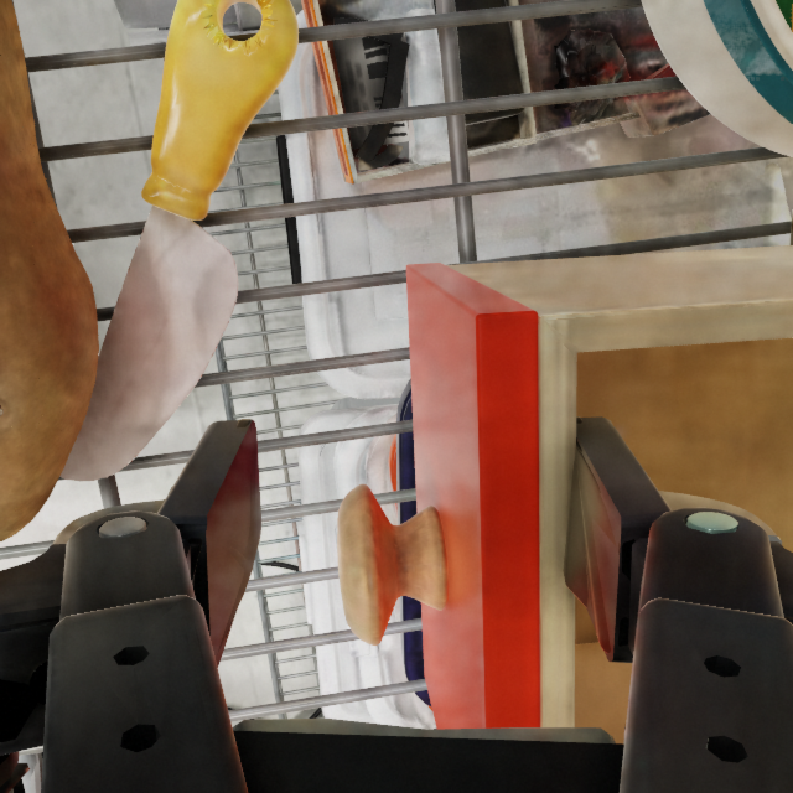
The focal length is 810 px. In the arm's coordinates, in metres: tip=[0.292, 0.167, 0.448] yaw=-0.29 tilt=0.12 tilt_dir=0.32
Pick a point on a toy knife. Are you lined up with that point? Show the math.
Toy knife: at (224, 93)
Where the gripper would land: (333, 257)
Error right in the image: about -0.035 m
Error up in the image: about 0.067 m
Image right, in the arm's axes = (cos(yaw), sin(yaw)) = (cos(-0.29), sin(-0.29)) = (0.958, -0.286)
Image up, in the arm's axes = (-sin(yaw), cos(yaw)) = (0.286, 0.958)
Move = error right * image right + error up * image up = -0.035 * (0.958, -0.286) + 0.067 * (0.286, 0.958) = (-0.014, 0.074) m
Target = tip + move = (0.292, 0.167) + (-0.014, 0.074) = (0.278, 0.241) m
Distance to move = sqrt((-0.014)^2 + 0.074^2) = 0.075 m
Lined up (within 0.02 m)? 0.075 >= 0.02, so no
